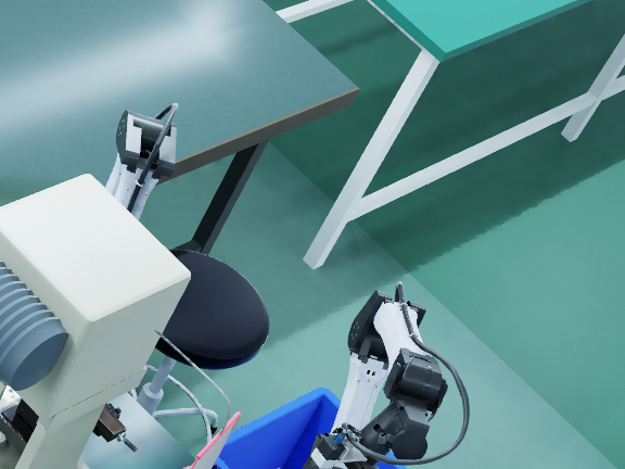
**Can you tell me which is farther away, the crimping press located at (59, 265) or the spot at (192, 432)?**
the spot at (192, 432)

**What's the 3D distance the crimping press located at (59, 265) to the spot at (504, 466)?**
2.37 meters

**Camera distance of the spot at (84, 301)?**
3.12 meters

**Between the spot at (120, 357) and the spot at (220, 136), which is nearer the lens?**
the spot at (120, 357)

